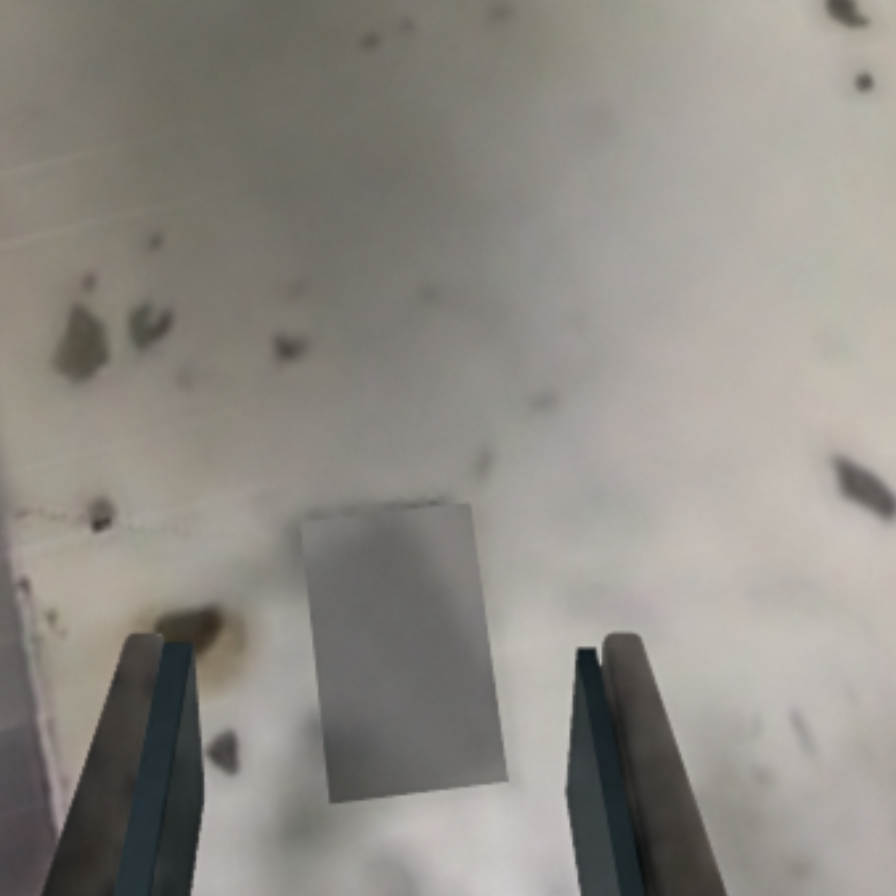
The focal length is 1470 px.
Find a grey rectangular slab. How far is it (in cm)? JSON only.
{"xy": [396, 579], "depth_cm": 17.8}
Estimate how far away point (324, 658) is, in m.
0.18
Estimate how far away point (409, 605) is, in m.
0.18
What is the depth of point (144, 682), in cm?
14.3
